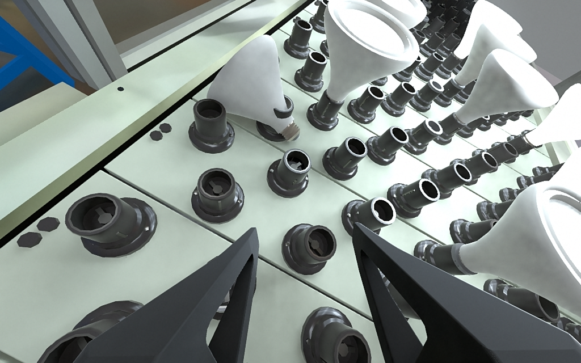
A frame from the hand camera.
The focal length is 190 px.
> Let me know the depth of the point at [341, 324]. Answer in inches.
7.4
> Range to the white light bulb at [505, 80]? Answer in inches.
11.2
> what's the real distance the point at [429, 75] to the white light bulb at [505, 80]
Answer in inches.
11.1
